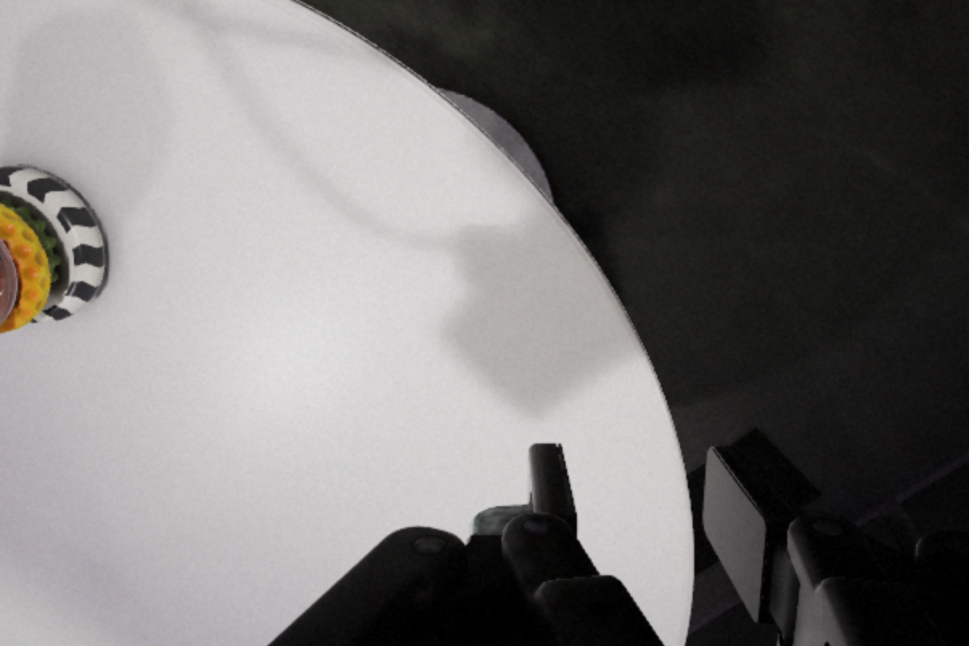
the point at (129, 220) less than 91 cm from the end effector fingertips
yes
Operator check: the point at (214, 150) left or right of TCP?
left
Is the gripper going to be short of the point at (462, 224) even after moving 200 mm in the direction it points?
yes
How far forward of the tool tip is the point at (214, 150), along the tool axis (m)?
0.302
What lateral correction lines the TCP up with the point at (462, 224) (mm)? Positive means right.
-53
